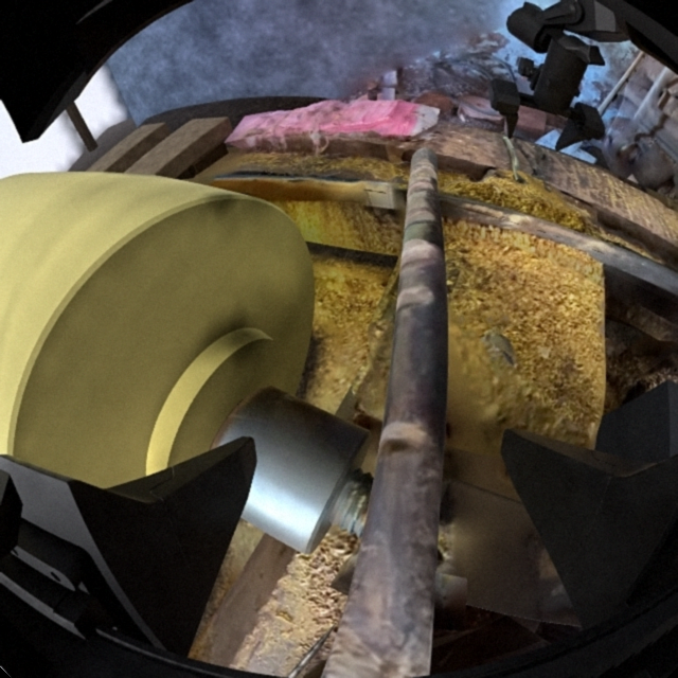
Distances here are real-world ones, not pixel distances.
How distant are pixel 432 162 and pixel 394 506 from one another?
0.408 m

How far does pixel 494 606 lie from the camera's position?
119mm

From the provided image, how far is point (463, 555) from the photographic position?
0.447 feet

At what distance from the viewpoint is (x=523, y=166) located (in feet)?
1.551

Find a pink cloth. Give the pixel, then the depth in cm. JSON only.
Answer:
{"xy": [320, 114], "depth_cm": 58.7}

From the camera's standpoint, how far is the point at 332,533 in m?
0.243

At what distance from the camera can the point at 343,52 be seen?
121.5 centimetres

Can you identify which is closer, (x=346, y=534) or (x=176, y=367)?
(x=176, y=367)

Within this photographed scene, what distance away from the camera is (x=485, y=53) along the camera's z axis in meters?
1.006

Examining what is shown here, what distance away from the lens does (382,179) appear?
18.99 inches

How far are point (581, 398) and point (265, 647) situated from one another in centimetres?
38.9

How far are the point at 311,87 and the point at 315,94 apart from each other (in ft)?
0.167

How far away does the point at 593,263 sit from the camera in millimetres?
314

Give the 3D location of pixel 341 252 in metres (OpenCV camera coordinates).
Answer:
(0.007, -0.227, 0.835)

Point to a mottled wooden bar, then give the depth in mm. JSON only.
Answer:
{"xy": [368, 645], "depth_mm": 86}

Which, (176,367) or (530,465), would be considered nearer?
(530,465)

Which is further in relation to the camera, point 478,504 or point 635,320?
point 635,320

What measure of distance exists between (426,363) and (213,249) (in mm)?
127

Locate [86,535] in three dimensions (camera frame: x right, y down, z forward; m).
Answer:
(-0.040, 0.031, 0.034)
